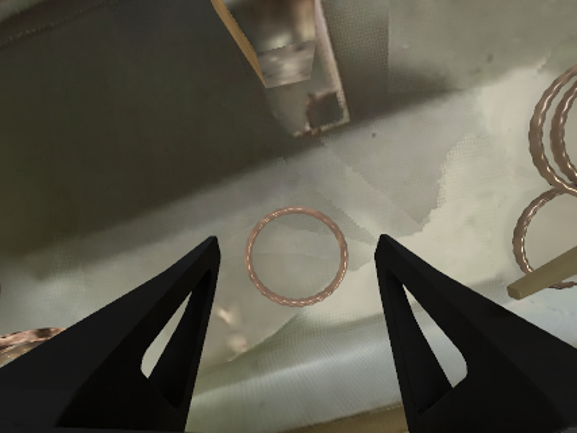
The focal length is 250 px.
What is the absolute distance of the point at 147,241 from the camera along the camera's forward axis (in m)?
0.144

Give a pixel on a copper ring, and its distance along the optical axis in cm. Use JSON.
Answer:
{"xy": [320, 215], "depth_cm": 13.2}

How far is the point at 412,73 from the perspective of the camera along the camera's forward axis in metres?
0.127

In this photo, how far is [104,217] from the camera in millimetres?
142

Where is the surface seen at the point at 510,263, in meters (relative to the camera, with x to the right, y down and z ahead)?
(0.120, 0.025, 0.140)

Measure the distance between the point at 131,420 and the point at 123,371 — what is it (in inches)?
0.56

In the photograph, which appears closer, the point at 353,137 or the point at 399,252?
the point at 399,252

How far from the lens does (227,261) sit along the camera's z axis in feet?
0.474

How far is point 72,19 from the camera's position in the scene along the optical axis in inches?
5.03

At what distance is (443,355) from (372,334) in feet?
0.112

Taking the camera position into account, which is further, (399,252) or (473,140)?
(473,140)

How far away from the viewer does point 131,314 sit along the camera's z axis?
2.47 inches

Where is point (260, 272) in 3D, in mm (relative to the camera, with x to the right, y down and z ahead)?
(-17, 32, 145)

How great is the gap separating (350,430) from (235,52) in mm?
192

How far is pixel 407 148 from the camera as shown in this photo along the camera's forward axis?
13.3cm

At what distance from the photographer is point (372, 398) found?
0.120 metres

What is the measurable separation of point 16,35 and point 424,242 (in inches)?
9.44

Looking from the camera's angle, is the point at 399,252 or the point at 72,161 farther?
the point at 72,161
